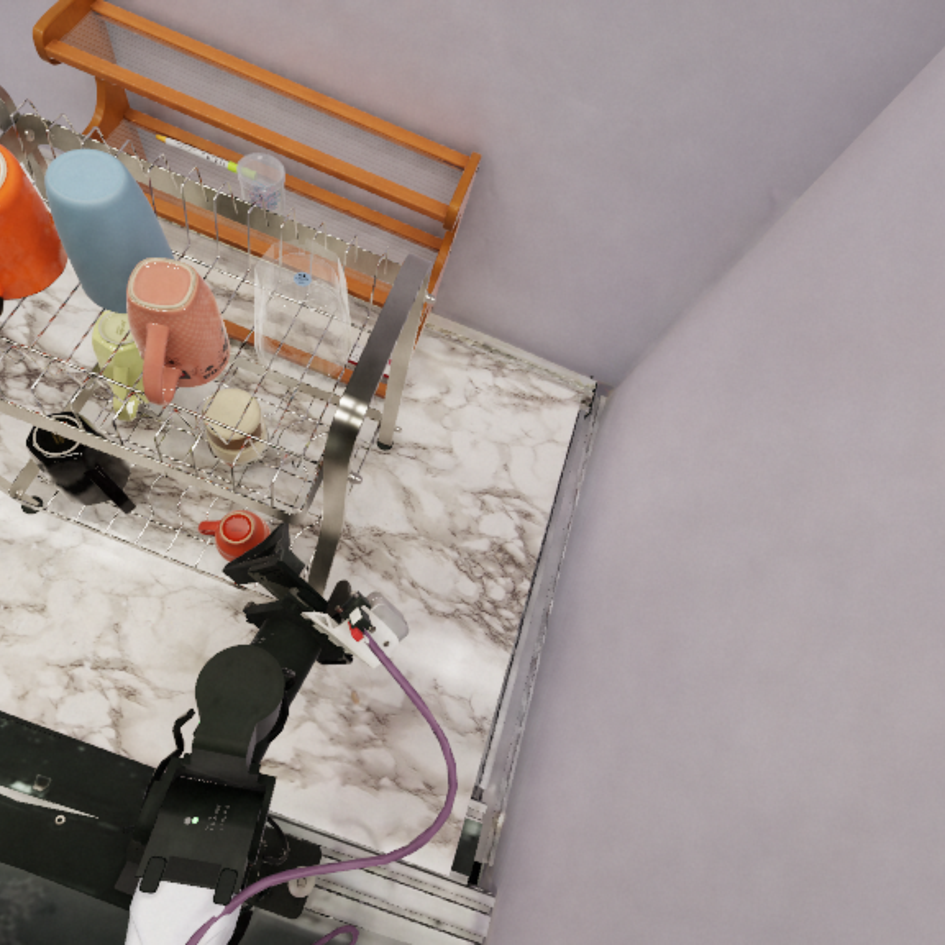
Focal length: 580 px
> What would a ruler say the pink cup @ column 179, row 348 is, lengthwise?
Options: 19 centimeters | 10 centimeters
10 centimeters
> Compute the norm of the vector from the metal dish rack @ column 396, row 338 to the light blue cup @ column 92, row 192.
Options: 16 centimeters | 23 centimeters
23 centimeters
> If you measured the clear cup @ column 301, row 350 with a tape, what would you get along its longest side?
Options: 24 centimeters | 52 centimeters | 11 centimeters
11 centimeters
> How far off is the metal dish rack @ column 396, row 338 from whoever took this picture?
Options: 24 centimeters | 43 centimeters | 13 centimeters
43 centimeters
